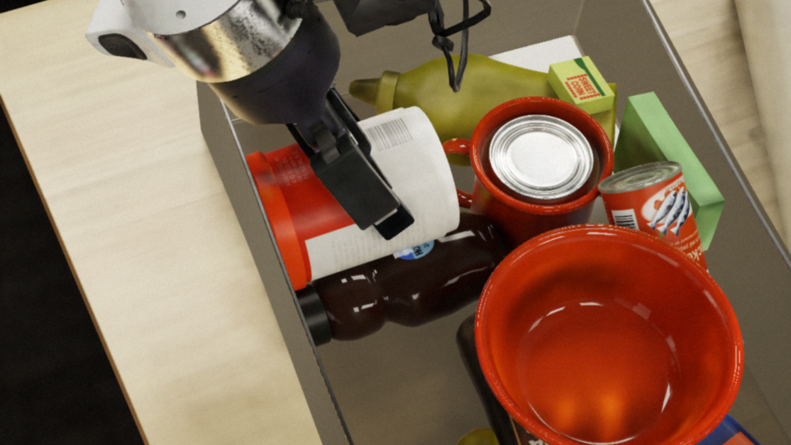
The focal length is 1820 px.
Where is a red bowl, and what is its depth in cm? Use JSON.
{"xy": [642, 330], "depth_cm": 112.6}
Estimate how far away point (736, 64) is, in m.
1.326
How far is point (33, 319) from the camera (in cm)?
232.2
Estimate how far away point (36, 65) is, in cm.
127.1
